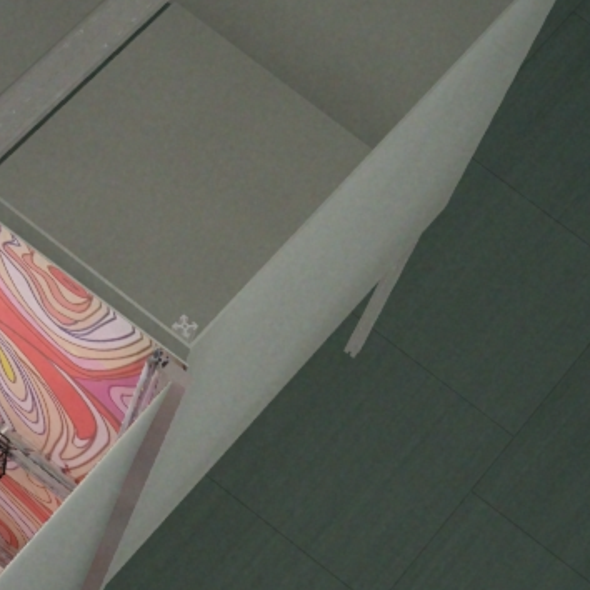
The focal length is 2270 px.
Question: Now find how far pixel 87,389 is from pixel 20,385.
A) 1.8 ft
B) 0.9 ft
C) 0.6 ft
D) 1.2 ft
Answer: C)

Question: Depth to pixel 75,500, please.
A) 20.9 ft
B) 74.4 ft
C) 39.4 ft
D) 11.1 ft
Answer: D)

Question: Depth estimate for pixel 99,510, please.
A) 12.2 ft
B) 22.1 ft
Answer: A)

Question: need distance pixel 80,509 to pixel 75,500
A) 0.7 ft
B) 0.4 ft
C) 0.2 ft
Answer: B)

